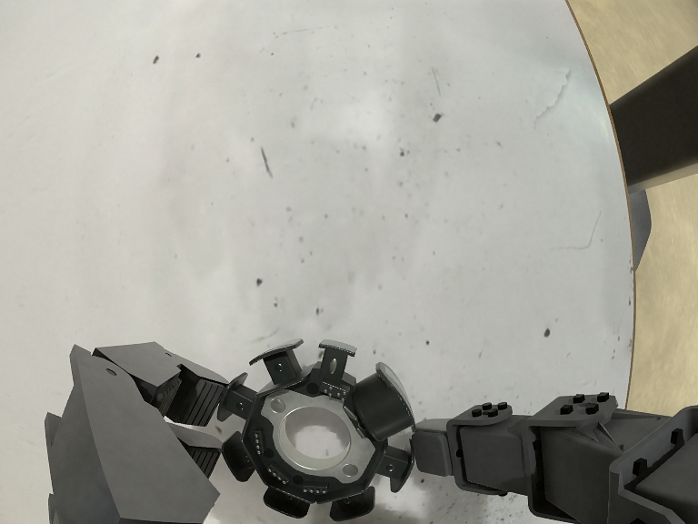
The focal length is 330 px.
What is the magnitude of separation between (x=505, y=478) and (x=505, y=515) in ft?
0.51

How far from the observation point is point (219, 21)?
190 millimetres

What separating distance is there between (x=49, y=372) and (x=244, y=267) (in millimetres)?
196

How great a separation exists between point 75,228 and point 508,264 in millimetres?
293

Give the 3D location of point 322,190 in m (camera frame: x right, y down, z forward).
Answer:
(-0.015, -0.040, 0.186)

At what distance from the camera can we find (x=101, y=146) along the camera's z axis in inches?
7.32

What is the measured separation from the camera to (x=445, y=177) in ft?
0.61

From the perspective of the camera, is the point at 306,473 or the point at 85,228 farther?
the point at 85,228

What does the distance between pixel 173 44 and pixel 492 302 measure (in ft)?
0.94

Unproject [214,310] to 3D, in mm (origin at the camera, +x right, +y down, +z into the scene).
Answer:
(-78, 28, 182)

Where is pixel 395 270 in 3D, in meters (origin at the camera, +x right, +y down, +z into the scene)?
(0.026, 0.005, 0.184)

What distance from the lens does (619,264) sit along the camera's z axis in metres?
0.19

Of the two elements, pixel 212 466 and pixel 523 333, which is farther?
pixel 523 333

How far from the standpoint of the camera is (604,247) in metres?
0.19

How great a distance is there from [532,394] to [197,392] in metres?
0.19

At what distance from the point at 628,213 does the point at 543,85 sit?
0.374 feet

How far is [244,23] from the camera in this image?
0.624ft

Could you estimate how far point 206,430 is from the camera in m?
0.18

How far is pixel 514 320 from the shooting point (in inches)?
7.23

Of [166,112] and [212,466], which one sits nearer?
[212,466]

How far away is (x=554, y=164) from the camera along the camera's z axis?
0.617ft
